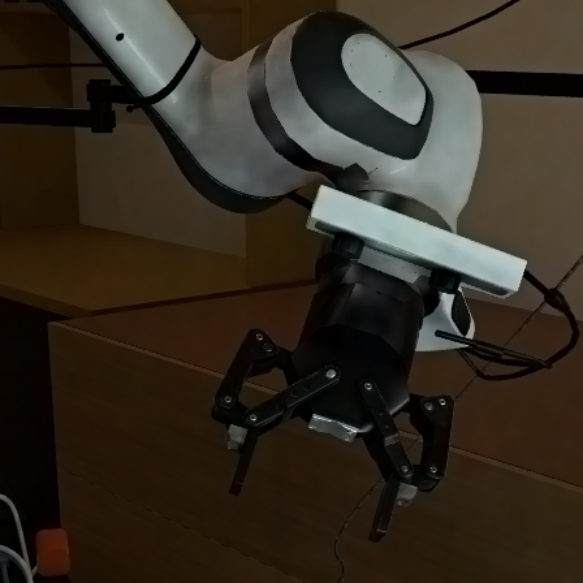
Prompt: how far away is pixel (540, 85) from the camera in this shot
Report lengths in m.
Response: 1.03

Prompt: Is the distance from the camera to pixel (285, 257) greater than the distance to pixel (273, 90)?
Response: yes

Prompt: Give me the depth of pixel (505, 582). Report lengths in m.
Response: 1.48

Prompt: Would you say pixel (350, 338) is behind pixel (276, 333), depth-wise, from the camera's view?
Response: no

Prompt: Is pixel (430, 575) at less than 1 m from the camera?
Response: no

Prompt: What's the length of the vector from pixel (285, 257) to pixel (350, 338) in m?
Response: 1.92

Prompt: Pixel (540, 85) is how far from pixel (276, 333) in m?
Response: 1.20

